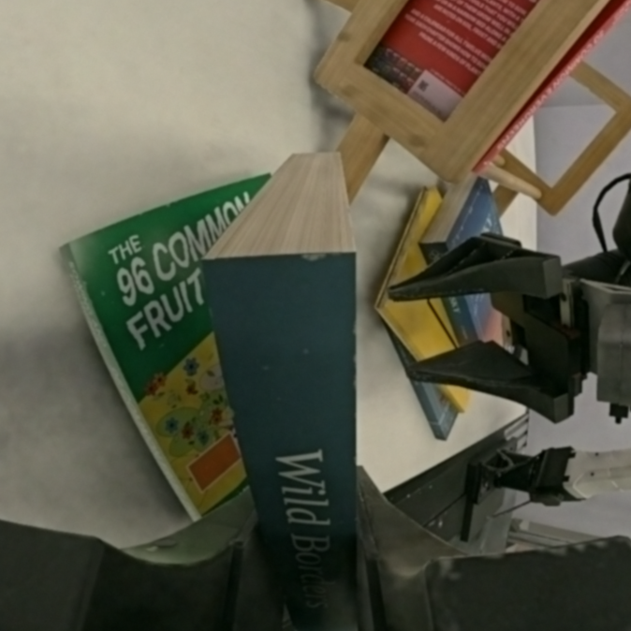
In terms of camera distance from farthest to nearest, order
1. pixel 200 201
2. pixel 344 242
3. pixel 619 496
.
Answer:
pixel 619 496 → pixel 200 201 → pixel 344 242

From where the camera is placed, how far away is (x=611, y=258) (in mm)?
248

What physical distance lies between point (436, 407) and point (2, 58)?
0.48 metres

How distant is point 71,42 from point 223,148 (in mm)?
116

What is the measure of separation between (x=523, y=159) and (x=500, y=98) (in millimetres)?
665

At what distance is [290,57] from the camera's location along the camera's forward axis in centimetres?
28.5

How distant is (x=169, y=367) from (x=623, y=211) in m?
0.29

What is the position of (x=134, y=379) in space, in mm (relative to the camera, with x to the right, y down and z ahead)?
(-88, 29, 193)

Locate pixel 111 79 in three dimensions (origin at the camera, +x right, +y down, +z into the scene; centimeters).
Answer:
(-11.2, -12.9, 19.0)

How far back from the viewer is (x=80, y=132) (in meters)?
0.18

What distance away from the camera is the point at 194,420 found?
8.61 inches

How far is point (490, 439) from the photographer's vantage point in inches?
25.91

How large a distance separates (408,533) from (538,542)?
3.299 ft

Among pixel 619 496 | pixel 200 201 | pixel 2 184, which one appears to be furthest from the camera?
pixel 619 496

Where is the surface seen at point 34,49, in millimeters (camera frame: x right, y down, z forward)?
(-144, -136, 155)

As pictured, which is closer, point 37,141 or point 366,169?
point 37,141

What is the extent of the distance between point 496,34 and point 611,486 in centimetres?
55.3

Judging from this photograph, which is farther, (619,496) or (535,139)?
(535,139)

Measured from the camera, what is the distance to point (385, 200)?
0.38 meters

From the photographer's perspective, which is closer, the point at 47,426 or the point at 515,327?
the point at 47,426

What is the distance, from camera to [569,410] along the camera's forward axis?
0.23 m

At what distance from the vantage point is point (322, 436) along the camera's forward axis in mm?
63

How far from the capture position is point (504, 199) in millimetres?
529
